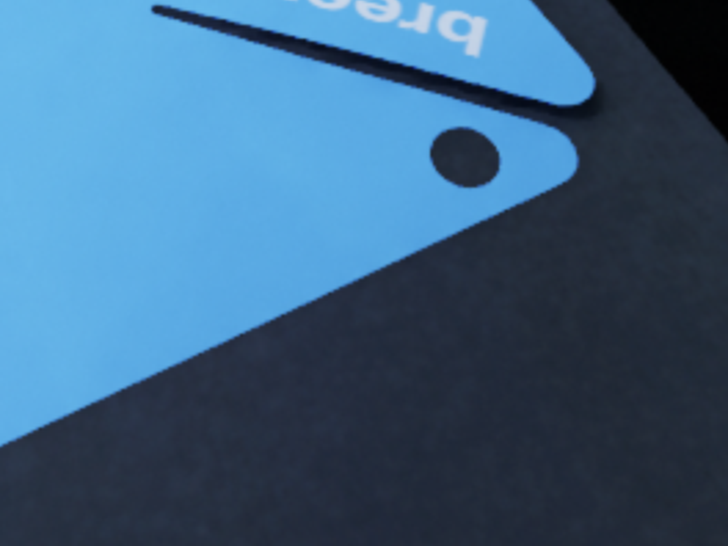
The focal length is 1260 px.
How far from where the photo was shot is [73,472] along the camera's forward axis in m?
0.215

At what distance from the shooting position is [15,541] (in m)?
0.208

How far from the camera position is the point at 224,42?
0.260m

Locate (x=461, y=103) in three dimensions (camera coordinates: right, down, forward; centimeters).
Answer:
(2.0, -3.5, 26.3)

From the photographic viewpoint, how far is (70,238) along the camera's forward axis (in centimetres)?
23.4

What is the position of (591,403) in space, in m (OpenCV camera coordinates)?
(0.040, 0.023, 0.238)

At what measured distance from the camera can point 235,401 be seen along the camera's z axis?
0.741 feet

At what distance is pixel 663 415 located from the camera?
0.239 metres

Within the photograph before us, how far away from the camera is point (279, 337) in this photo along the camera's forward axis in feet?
0.765

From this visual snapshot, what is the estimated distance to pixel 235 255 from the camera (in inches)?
9.40

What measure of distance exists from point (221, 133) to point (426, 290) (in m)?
0.051

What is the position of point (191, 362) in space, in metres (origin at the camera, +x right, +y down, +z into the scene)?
(-0.031, 0.016, 0.228)

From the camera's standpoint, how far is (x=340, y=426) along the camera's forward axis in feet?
0.746
